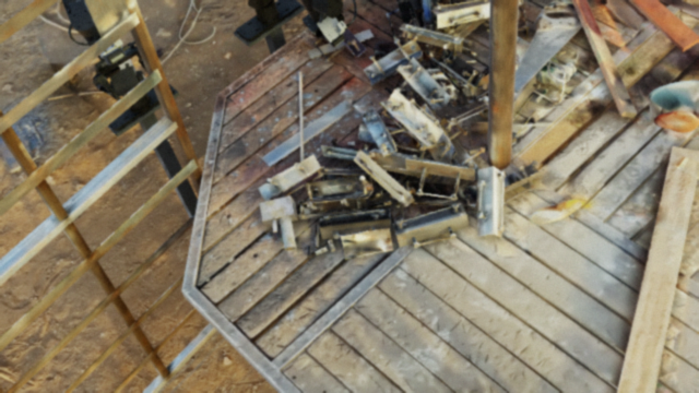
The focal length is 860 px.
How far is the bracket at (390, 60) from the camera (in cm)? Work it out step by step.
Actual size ≈ 15.7 cm
Opposite edges: (368, 75), (417, 43)
Apparent size = sqrt((417 - 368)^2 + (75 - 43)^2) = 59 px
Depth = focal length * actual size / apparent size = 860 * 15.7 / 59 = 228.8 cm
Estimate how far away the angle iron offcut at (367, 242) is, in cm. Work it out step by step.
Actual size ≈ 11.1 cm
Opposite edges: (344, 247), (390, 238)
Apparent size = sqrt((390 - 344)^2 + (247 - 238)^2) = 47 px
Depth = focal length * actual size / apparent size = 860 * 11.1 / 47 = 203.1 cm
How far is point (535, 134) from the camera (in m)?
2.14
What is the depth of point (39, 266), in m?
3.04
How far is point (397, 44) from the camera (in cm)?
225.6
